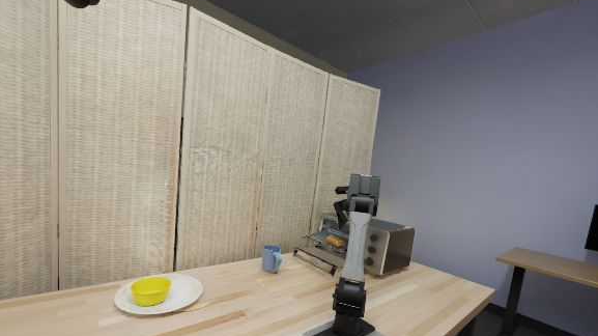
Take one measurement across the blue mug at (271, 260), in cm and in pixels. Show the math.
Physical size ≈ 12.7 cm
Edge pixels: (271, 244), (271, 272)
Apparent size = 272 - 244 = 28 px
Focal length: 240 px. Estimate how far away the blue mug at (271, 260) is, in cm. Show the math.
Depth = focal length · physical size / apparent size = 240 · 12.7 / 28 = 108.9 cm
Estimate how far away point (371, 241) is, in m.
1.113
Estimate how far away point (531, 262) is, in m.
1.817
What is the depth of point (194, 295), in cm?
79.1
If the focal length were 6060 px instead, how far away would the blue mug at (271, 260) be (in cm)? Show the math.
Depth = focal length · physical size / apparent size = 6060 · 12.7 / 28 = 2748.6 cm
